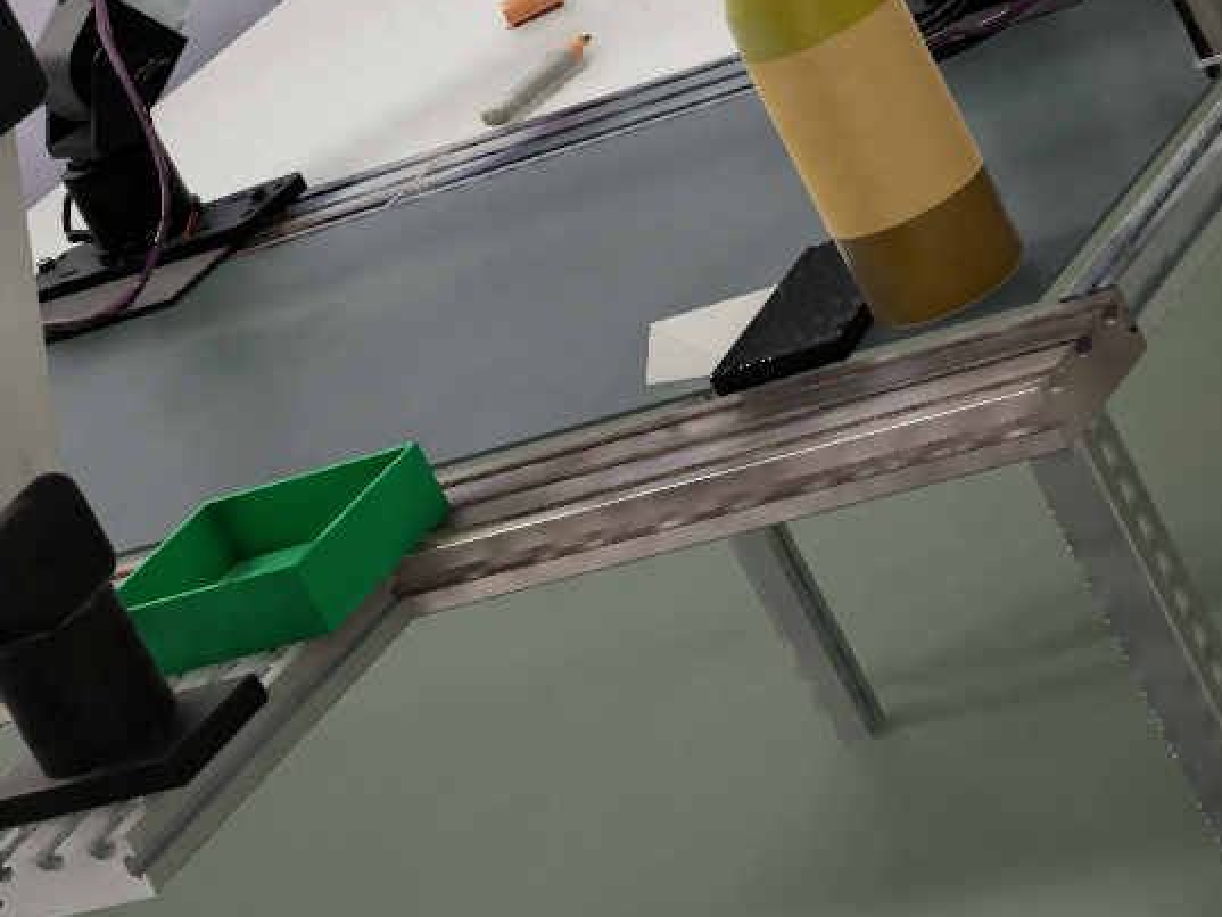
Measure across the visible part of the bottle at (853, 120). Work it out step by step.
Real span ≈ 7.3 cm
Edge pixels: (789, 152), (942, 76)
Span in pixels = √((942 − 789)² + (152 − 76)²) = 171 px
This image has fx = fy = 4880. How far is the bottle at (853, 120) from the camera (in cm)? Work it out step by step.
Distance = focal length × real span ÷ span in pixels = 4880 × 7.3 ÷ 171 = 208.3 cm
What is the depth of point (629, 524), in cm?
211.9
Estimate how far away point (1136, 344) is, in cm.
205.8
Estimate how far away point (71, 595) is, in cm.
202.9
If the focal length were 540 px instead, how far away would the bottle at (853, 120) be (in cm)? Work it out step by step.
Distance = focal length × real span ÷ span in pixels = 540 × 7.3 ÷ 171 = 23.1 cm
